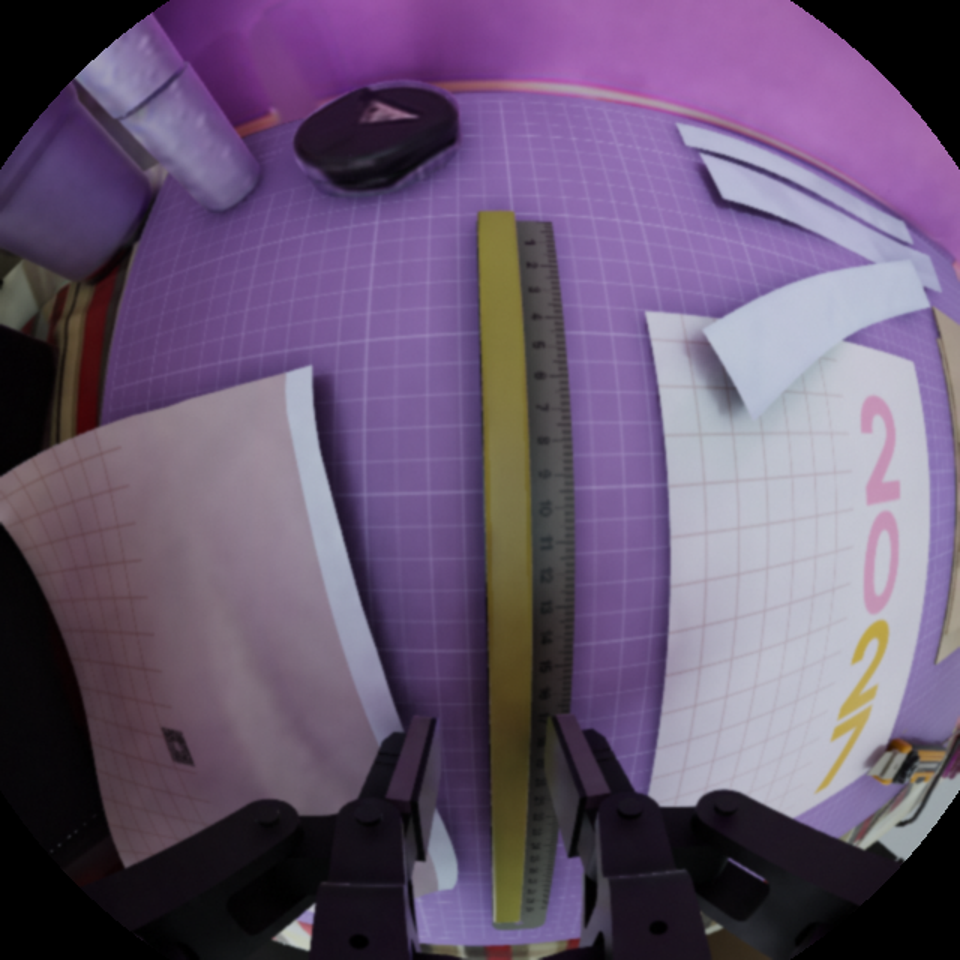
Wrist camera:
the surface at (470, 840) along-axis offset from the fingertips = 1.0 inches
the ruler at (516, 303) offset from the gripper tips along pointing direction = 0.6 inches
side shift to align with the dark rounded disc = 1.7 inches to the left
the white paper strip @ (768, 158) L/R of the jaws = right
